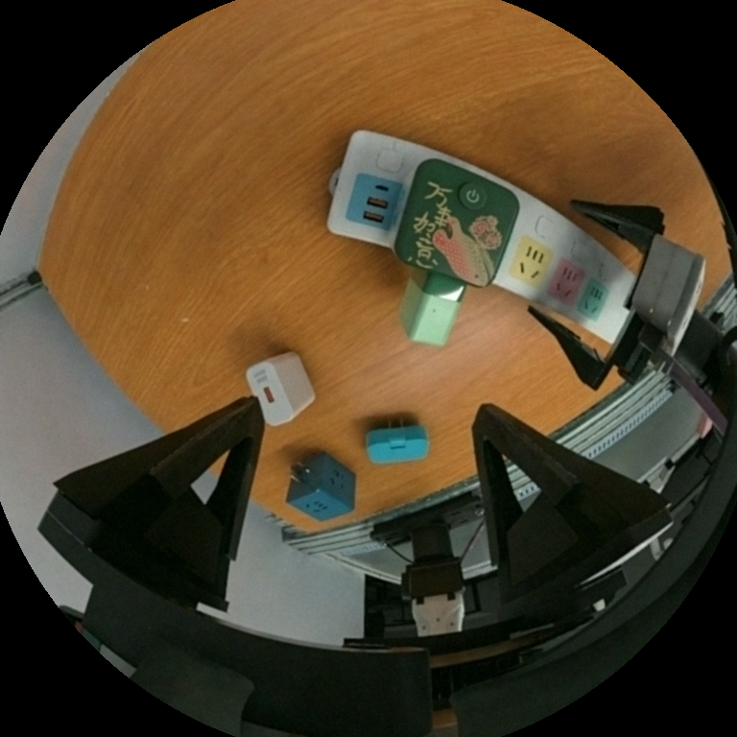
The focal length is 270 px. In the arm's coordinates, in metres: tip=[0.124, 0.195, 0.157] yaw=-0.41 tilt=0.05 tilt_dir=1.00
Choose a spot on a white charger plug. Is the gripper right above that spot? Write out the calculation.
White charger plug: pixel (287, 394)
Going straight down, the gripper lands at: (369, 301)
Gap right in the image ≈ -0.061 m
Gap up in the image ≈ -0.057 m
Image right, in the arm's axes = (cos(yaw), sin(yaw)) = (cos(-0.41), sin(-0.41)) = (0.917, -0.399)
Image up, in the arm's axes = (-sin(yaw), cos(yaw)) = (0.399, 0.917)
Move = gap right × image right + gap up × image up = -0.061 × (0.917, -0.399) + (-0.057) × (0.399, 0.917) = (-0.079, -0.028) m
Goal = tip + move = (0.124, 0.195) + (-0.079, -0.028) = (0.045, 0.167) m
Distance to move = √((-0.079)² + (-0.028)²) = 0.084 m
Lined up (within 0.02 m)? 0.084 ≥ 0.02, so no
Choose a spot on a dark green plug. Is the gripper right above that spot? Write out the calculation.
Dark green plug: pixel (439, 200)
Going straight down, the gripper lands at: (369, 301)
Gap right in the image ≈ 0.029 m
Gap up in the image ≈ 0.080 m
Image right, in the arm's axes = (cos(yaw), sin(yaw)) = (cos(-0.41), sin(-0.41)) = (0.917, -0.399)
Image up, in the arm's axes = (-sin(yaw), cos(yaw)) = (0.399, 0.917)
Move = gap right × image right + gap up × image up = 0.029 × (0.917, -0.399) + 0.080 × (0.399, 0.917) = (0.059, 0.062) m
Goal = tip + move = (0.124, 0.195) + (0.059, 0.062) = (0.183, 0.257) m
Distance to move = √(0.059² + 0.062²) = 0.086 m
Lined up (within 0.02 m)? 0.086 ≥ 0.02, so no
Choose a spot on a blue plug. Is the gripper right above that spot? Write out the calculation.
Blue plug: pixel (316, 479)
Going straight down, the gripper lands at: (369, 301)
Gap right in the image ≈ -0.052 m
Gap up in the image ≈ -0.185 m
Image right, in the arm's axes = (cos(yaw), sin(yaw)) = (cos(-0.41), sin(-0.41)) = (0.917, -0.399)
Image up, in the arm's axes = (-sin(yaw), cos(yaw)) = (0.399, 0.917)
Move = gap right × image right + gap up × image up = -0.052 × (0.917, -0.399) + (-0.185) × (0.399, 0.917) = (-0.121, -0.149) m
Goal = tip + move = (0.124, 0.195) + (-0.121, -0.149) = (0.003, 0.046) m
Distance to move = √((-0.121)² + (-0.149)²) = 0.192 m
Lined up (within 0.02 m)? 0.192 ≥ 0.02, so no
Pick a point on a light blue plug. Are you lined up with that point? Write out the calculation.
Light blue plug: pixel (390, 441)
Going straight down, the gripper lands at: (369, 301)
Gap right in the image ≈ 0.025 m
Gap up in the image ≈ -0.131 m
Image right, in the arm's axes = (cos(yaw), sin(yaw)) = (cos(-0.41), sin(-0.41)) = (0.917, -0.399)
Image up, in the arm's axes = (-sin(yaw), cos(yaw)) = (0.399, 0.917)
Move = gap right × image right + gap up × image up = 0.025 × (0.917, -0.399) + (-0.131) × (0.399, 0.917) = (-0.029, -0.130) m
Goal = tip + move = (0.124, 0.195) + (-0.029, -0.130) = (0.095, 0.065) m
Distance to move = √((-0.029)² + (-0.130)²) = 0.133 m
Lined up (within 0.02 m)? 0.133 ≥ 0.02, so no
